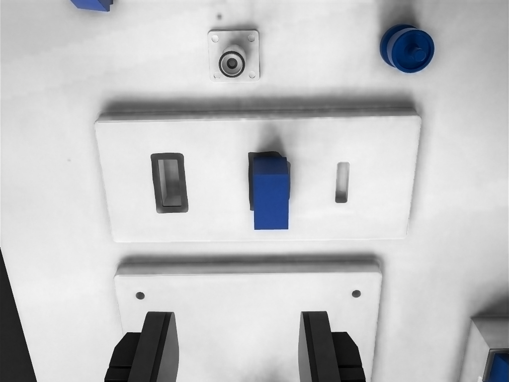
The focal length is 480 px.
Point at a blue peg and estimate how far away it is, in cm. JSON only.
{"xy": [275, 187], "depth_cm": 16.3}
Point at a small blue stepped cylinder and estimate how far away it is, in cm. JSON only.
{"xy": [416, 54], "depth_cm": 14.8}
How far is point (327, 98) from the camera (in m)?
0.18
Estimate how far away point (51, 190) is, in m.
0.19
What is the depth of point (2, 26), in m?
0.17
